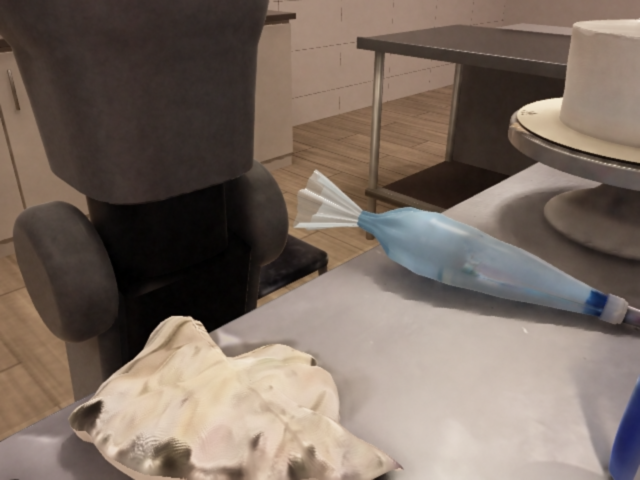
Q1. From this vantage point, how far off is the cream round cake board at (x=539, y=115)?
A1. ~64.1 cm.

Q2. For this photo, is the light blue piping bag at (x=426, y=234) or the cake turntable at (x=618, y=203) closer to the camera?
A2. The light blue piping bag.

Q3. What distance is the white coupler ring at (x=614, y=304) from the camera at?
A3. ~47.2 cm.

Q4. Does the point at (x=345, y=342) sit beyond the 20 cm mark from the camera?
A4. Yes.

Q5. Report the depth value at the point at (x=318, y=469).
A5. ~32.7 cm.

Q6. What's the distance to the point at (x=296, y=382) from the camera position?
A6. ~38.0 cm.

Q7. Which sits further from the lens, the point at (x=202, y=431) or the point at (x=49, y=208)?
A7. The point at (x=49, y=208).

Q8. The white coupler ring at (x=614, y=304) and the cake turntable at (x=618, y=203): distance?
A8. ~19.2 cm.

